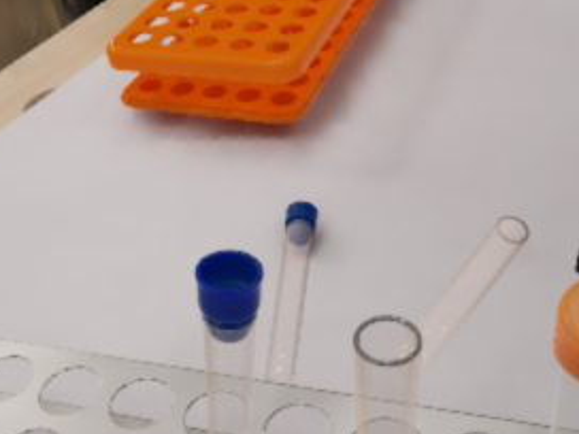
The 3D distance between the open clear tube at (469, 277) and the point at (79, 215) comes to twenty-one centimetres.
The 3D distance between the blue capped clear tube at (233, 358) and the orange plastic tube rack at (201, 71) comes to twenty-eight centimetres.
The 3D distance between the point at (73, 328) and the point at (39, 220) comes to nine centimetres.
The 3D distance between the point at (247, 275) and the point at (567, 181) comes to twenty-six centimetres.
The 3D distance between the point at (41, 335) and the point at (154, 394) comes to seven centimetres.
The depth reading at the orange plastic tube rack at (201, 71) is forty-four centimetres.
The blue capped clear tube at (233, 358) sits nineteen centimetres from the camera.
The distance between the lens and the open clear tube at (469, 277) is thirty-two centimetres.
